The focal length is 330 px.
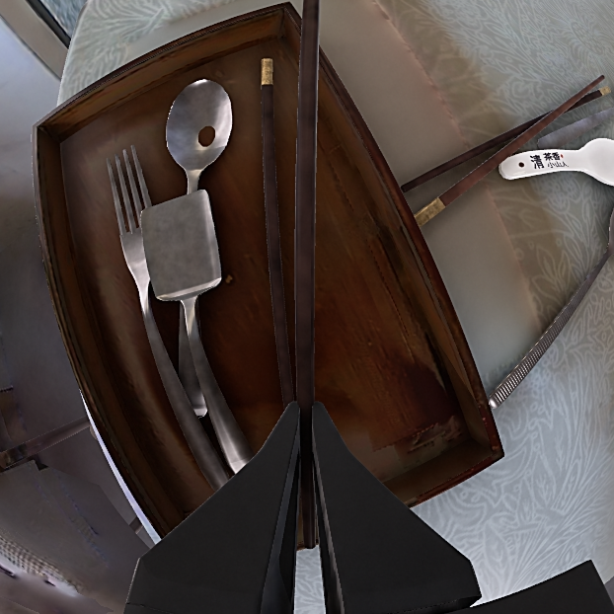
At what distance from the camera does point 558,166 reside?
0.498ft

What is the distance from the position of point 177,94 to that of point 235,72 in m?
0.038

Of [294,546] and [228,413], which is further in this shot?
[228,413]

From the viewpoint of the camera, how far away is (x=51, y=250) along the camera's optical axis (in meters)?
0.142

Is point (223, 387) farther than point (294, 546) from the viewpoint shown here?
Yes

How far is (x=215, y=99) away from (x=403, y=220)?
0.414ft

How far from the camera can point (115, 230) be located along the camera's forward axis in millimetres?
165

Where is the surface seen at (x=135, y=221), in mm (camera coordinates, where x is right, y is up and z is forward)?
(-95, 45, 164)

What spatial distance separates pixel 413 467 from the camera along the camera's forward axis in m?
0.162

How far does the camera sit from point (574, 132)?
0.163 meters

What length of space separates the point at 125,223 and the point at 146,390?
92mm

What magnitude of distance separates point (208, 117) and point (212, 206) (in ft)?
0.181

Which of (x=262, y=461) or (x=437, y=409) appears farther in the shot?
(x=437, y=409)

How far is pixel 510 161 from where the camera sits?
16.1 centimetres

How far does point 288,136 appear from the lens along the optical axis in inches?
6.47

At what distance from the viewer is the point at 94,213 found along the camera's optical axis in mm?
165

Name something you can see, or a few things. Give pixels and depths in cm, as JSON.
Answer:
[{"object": "flat metal utensil", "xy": [174, 223], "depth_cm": 15.5}, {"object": "silver steel spoon", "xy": [190, 154], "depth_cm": 16.2}, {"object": "white ceramic spoon", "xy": [601, 152], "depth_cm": 16.2}, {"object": "silver steel fork", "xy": [201, 442], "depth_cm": 15.6}]

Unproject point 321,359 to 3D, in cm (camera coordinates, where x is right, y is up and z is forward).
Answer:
(0.7, -2.6, 16.3)
